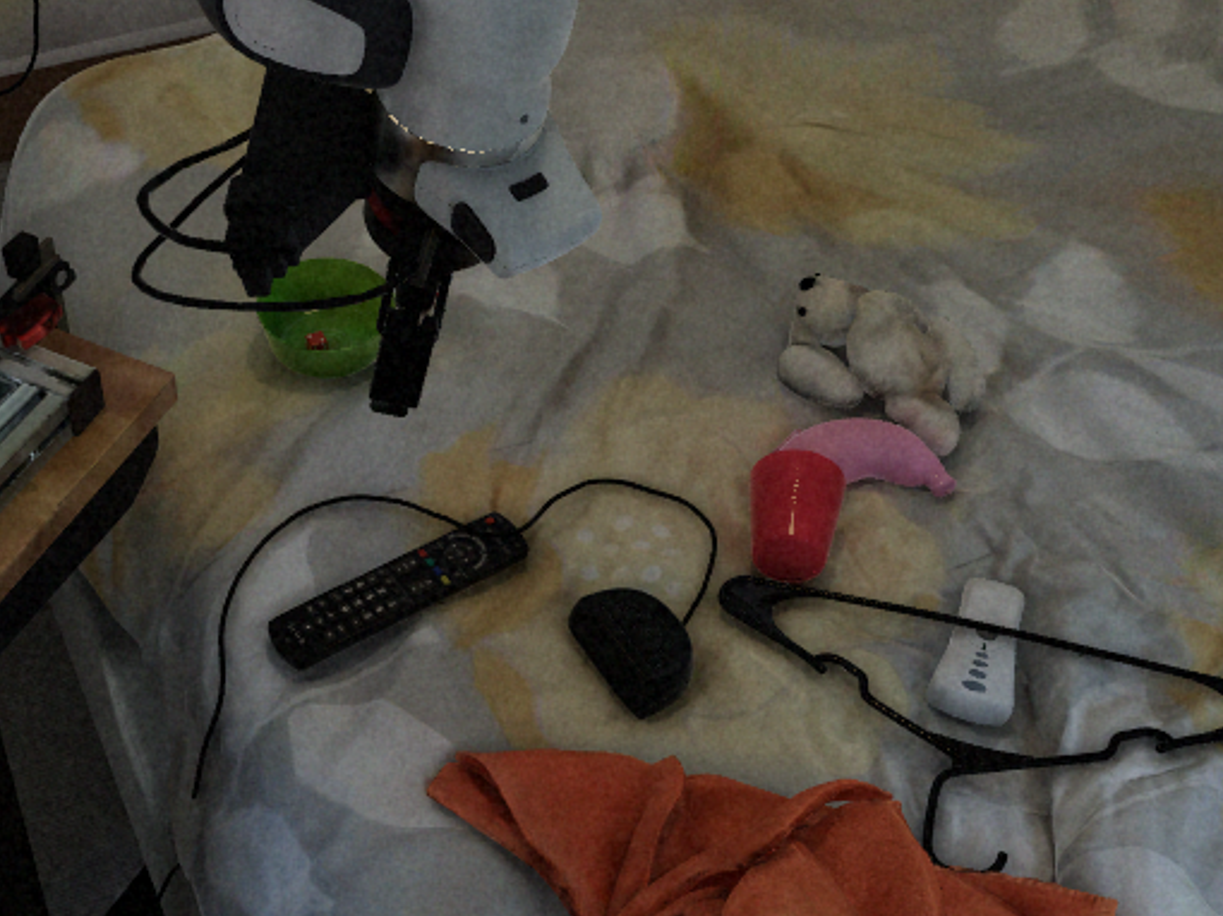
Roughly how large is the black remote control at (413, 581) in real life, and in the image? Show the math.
True span ≈ 20.0 cm
Endpoints: (275, 651), (503, 537)
Apparent span = √((503 − 275)² + (651 − 537)²) = 255 px
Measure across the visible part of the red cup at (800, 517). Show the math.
True span ≈ 6.7 cm
Endpoints: (750, 507), (836, 524)
Apparent span = √((836 − 750)² + (524 − 507)²) = 88 px
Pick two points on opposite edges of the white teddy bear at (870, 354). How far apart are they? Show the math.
True span ≈ 17.6 cm
Endpoints: (794, 321), (977, 402)
Apparent span = √((977 − 794)² + (402 − 321)²) = 200 px
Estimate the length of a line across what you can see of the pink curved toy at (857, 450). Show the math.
True span ≈ 13.2 cm
Endpoints: (784, 440), (939, 462)
Apparent span = √((939 − 784)² + (462 − 440)²) = 157 px
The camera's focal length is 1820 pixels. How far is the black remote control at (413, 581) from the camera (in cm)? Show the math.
Distance from the camera = focal length × true span ÷ apparent span = 1820 × 20.0 ÷ 255 = 142.7 cm
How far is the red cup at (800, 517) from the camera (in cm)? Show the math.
Distance from the camera = focal length × true span ÷ apparent span = 1820 × 6.7 ÷ 88 = 138.6 cm
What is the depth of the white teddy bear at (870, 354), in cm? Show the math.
Distance from the camera = focal length × true span ÷ apparent span = 1820 × 17.6 ÷ 200 = 160.2 cm
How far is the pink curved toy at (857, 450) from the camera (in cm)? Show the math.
Distance from the camera = focal length × true span ÷ apparent span = 1820 × 13.2 ÷ 157 = 153.0 cm
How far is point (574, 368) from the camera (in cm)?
156.9
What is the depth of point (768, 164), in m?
1.772
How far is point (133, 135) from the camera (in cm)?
174.7
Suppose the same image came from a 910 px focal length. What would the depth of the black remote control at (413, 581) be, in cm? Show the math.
Distance from the camera = focal length × true span ÷ apparent span = 910 × 20.0 ÷ 255 = 71.4 cm
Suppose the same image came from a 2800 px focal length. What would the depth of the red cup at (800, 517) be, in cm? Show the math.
Distance from the camera = focal length × true span ÷ apparent span = 2800 × 6.7 ÷ 88 = 213.2 cm
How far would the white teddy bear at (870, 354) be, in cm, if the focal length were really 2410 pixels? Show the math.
Distance from the camera = focal length × true span ÷ apparent span = 2410 × 17.6 ÷ 200 = 212.1 cm
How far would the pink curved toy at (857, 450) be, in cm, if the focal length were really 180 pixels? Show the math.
Distance from the camera = focal length × true span ÷ apparent span = 180 × 13.2 ÷ 157 = 15.1 cm
